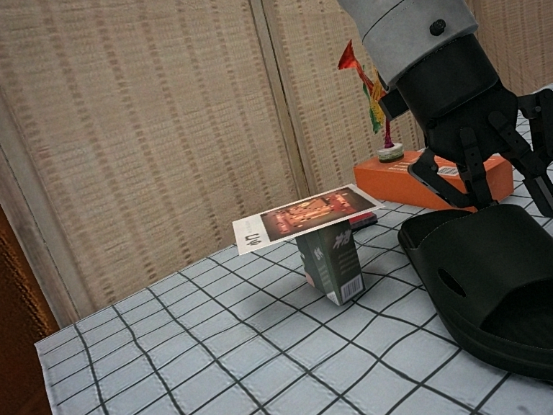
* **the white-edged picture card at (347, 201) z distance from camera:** 415 mm
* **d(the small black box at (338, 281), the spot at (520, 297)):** 148 mm
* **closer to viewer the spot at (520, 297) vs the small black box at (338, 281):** the spot at (520, 297)
